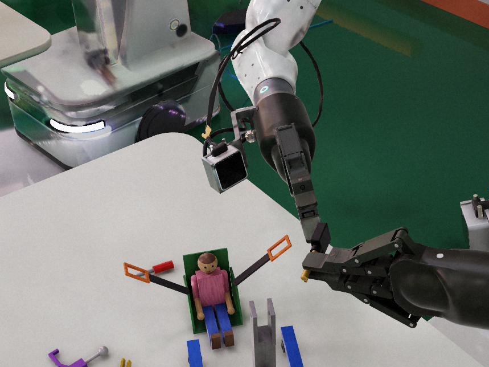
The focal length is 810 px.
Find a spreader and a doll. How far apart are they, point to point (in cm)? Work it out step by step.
Spreader: pixel (78, 366), depth ~ 104.8 cm
Doll: pixel (205, 295), depth ~ 111.2 cm
Gap in the image plane ~ 18.0 cm
Depth gap = 111.2 - 104.8 = 6.4 cm
Straight-line distance = sqrt(gap in the image plane**2 + depth gap**2) = sqrt(18.0**2 + 6.4**2) = 19.1 cm
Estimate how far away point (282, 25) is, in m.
1.20
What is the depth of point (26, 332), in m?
1.11
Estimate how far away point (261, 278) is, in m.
1.19
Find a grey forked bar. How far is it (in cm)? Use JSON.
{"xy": [261, 343], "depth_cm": 74.1}
